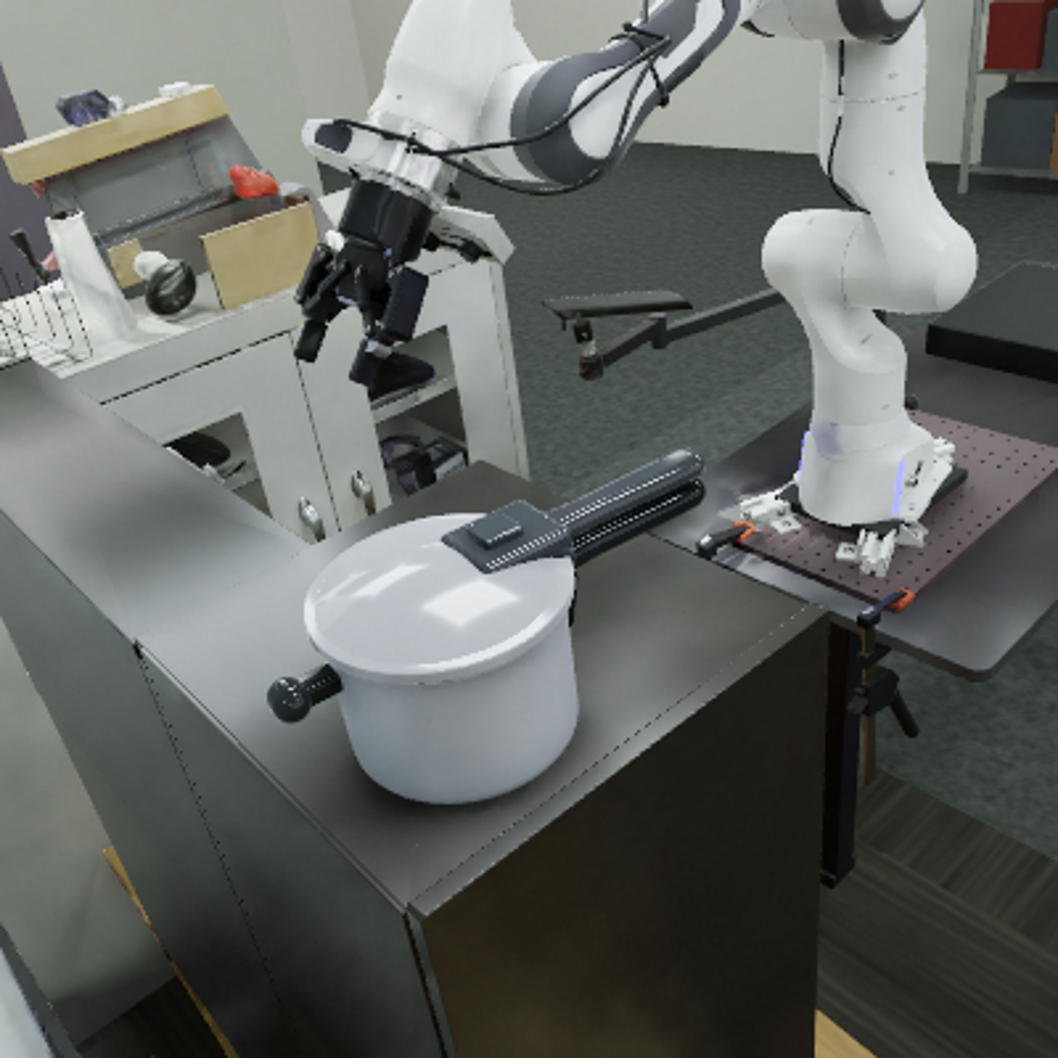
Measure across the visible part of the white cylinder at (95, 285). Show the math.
Actual span ≈ 20.2 cm
Opposite edges: (72, 209), (113, 343)
Apparent span = sqrt((113 - 72)^2 + (343 - 209)^2) = 140 px
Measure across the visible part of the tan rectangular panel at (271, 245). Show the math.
Actual span ≈ 19.5 cm
Opposite edges: (208, 268), (317, 229)
Apparent span = sqrt((317 - 208)^2 + (268 - 229)^2) = 116 px
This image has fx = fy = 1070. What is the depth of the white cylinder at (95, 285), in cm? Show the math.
Depth = focal length * actual span / apparent span = 1070 * 20.2 / 140 = 154.4 cm
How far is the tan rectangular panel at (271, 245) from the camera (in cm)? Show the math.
Depth = focal length * actual span / apparent span = 1070 * 19.5 / 116 = 179.9 cm
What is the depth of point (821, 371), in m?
1.353
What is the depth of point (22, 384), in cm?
108.5
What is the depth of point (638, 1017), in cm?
60.7
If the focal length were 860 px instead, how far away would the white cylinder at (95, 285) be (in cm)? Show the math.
Depth = focal length * actual span / apparent span = 860 * 20.2 / 140 = 124.1 cm
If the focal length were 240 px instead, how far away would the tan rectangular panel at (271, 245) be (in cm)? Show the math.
Depth = focal length * actual span / apparent span = 240 * 19.5 / 116 = 40.3 cm
